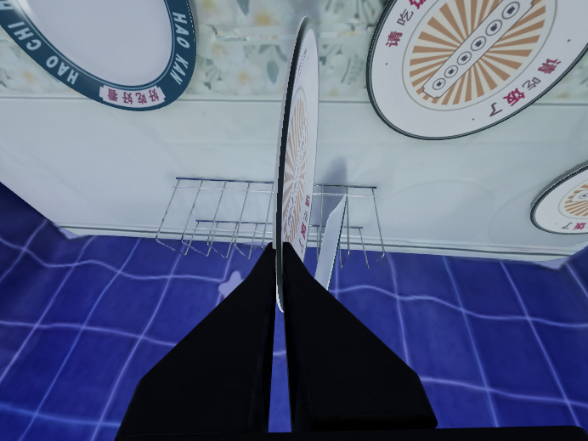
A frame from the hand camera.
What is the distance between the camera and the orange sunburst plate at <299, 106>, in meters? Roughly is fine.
I'd say 0.16 m.
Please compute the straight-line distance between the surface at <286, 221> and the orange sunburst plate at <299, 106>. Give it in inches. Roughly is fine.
I get 3 in.
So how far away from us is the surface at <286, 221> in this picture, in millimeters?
Roughly 157 mm.
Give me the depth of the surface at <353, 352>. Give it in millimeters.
Around 50 mm.
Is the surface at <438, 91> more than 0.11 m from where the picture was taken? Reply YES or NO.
YES
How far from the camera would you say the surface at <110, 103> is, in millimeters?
Looks like 277 mm.
